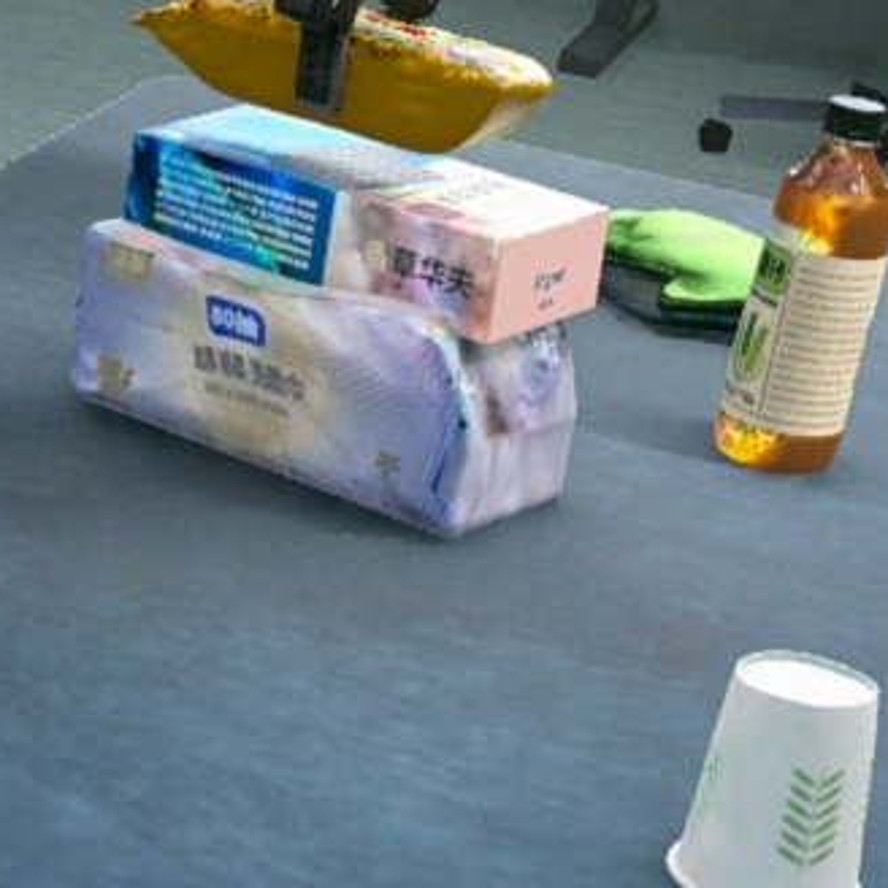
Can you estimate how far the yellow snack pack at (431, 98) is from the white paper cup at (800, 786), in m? The direct distance between the white paper cup at (800, 786) and the yellow snack pack at (431, 98) works out to 0.42 meters.
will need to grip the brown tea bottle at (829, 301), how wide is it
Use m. Width-wise, the brown tea bottle at (829, 301) comes in at 0.06 meters.
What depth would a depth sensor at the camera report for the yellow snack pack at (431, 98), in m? The z-distance from the camera to the yellow snack pack at (431, 98) is 1.62 meters.
